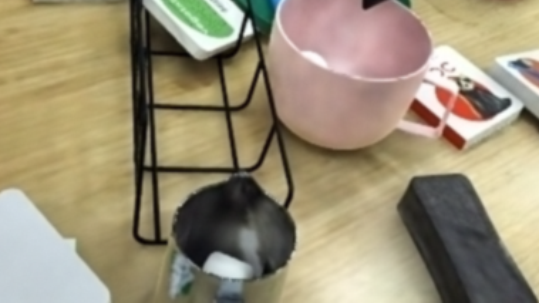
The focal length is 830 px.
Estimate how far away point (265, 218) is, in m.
0.491
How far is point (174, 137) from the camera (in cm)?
62.1
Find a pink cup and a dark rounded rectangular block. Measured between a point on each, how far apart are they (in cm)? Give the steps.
Pink cup: pixel (371, 64), depth: about 71.4 cm
Dark rounded rectangular block: pixel (424, 211), depth: about 58.2 cm
Difference in the image plane: about 10.5 cm
Depth difference = 71.4 - 58.2 = 13.2 cm
Total distance = sqrt(difference in the image plane^2 + depth difference^2) = sqrt(10.5^2 + 13.2^2) = 16.9 cm
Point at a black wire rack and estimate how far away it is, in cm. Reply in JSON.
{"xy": [141, 64], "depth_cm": 50.7}
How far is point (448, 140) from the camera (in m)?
0.695
